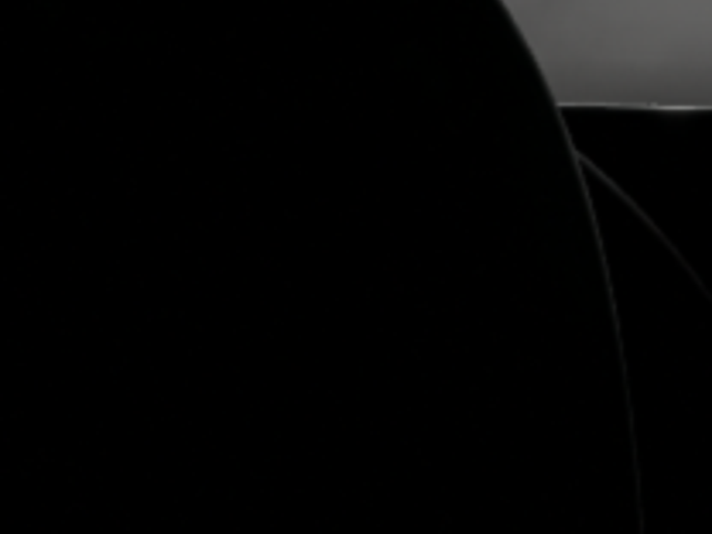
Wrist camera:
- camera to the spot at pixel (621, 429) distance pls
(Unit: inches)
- Estimated at 4.3 in.
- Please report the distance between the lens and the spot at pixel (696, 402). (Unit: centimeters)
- Its depth is about 13.9 cm.
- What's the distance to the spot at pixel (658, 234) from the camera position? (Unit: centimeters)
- The depth is 14.4 cm.
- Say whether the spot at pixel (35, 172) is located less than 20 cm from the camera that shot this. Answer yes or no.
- yes
